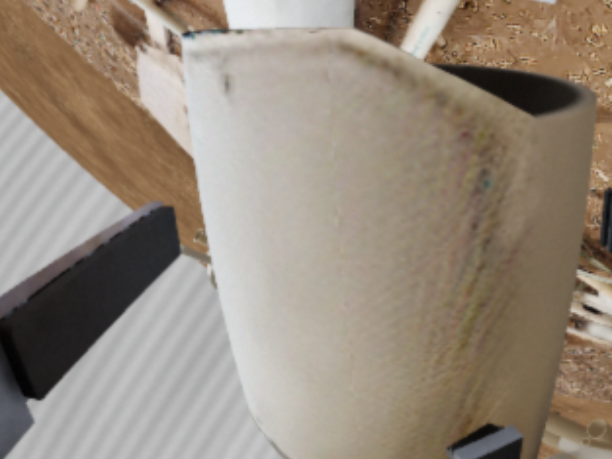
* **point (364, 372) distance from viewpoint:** 7 cm.
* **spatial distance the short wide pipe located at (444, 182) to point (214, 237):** 4 cm.
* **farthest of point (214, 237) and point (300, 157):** Point (214, 237).
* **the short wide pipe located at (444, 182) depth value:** 6 cm.
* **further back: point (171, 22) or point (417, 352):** Point (171, 22).
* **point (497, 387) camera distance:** 8 cm.
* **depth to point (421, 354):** 7 cm.
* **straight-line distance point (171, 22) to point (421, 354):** 66 cm.
